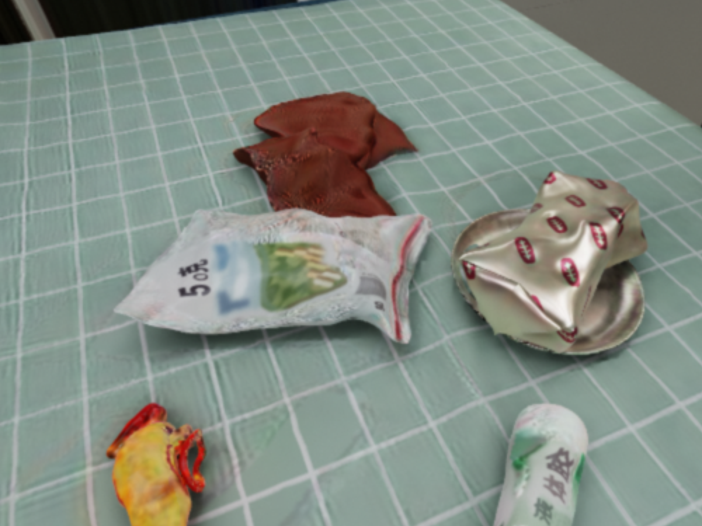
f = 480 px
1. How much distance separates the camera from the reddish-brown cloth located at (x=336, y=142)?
426 millimetres.
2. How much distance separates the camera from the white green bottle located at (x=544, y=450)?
251 millimetres.
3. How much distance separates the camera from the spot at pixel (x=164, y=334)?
332 millimetres.
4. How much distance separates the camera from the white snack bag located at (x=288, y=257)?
321 millimetres.
